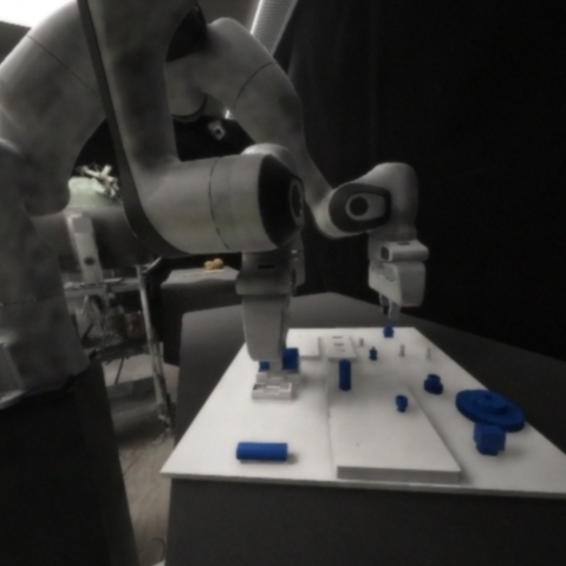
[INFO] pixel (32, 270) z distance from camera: 384 mm
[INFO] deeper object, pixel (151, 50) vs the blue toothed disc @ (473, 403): the blue toothed disc @ (473, 403)
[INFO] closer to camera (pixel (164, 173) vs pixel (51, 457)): pixel (164, 173)
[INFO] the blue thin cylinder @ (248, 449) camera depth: 236 mm
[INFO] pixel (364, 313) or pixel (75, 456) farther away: pixel (364, 313)
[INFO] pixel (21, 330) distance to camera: 377 mm
